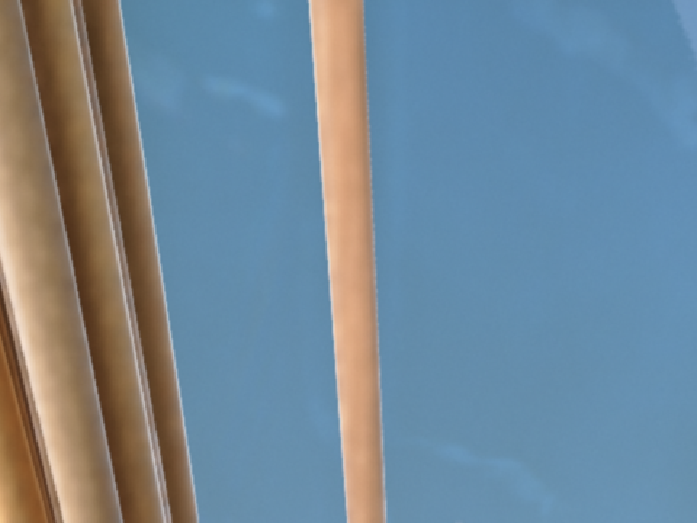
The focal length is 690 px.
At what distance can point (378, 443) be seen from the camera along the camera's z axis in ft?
0.36

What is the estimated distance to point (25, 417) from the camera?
0.09 metres

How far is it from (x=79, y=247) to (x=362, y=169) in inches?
1.46

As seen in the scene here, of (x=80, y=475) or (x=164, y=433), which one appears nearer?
(x=80, y=475)

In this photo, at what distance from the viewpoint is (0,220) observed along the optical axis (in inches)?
2.77

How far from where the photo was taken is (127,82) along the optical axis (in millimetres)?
90

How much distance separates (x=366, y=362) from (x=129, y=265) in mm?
37

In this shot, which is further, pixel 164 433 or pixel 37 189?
pixel 164 433

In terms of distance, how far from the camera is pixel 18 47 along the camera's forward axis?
0.07 m

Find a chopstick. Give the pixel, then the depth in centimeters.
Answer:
(330, 50), 8.7 centimeters

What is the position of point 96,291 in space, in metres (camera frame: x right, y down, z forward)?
(-0.030, 0.004, 0.082)

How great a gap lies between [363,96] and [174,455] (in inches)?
2.48

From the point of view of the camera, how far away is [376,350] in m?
0.10

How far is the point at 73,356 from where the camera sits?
3.05 inches

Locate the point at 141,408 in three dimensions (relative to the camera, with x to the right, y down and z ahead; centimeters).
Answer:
(-2.7, 1.9, 9.1)

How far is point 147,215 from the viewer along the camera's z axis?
97 millimetres

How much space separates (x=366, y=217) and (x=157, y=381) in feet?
0.13

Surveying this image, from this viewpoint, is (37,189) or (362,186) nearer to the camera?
(37,189)
